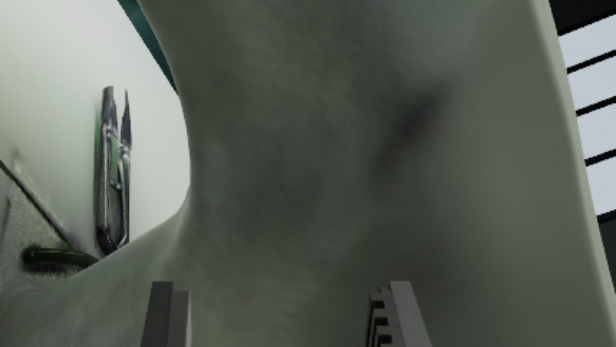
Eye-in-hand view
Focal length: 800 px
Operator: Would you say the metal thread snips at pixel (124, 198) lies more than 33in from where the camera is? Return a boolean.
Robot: false
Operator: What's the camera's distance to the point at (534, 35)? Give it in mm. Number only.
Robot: 177
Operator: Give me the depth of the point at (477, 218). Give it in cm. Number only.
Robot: 20.0
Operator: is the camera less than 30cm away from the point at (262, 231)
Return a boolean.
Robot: true
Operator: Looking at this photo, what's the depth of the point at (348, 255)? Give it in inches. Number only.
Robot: 8.2
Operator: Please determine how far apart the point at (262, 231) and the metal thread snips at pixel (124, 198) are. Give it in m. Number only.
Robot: 0.238
